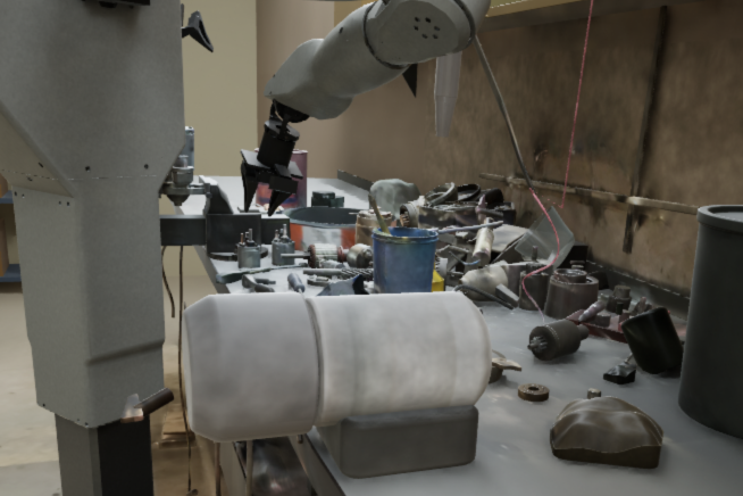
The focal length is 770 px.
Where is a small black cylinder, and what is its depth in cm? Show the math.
Position in the image: (667, 349)
Edge pixels: (641, 312), (665, 370)
Apparent size = sqrt((665 - 641)^2 + (370 - 312)^2) = 63 px
True size ≈ 9.1 cm
Depth = focal length * true size / apparent size = 770 * 9.1 / 63 = 111.2 cm
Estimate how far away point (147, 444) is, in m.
1.433
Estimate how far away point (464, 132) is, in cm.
234.7
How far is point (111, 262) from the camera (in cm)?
125.8
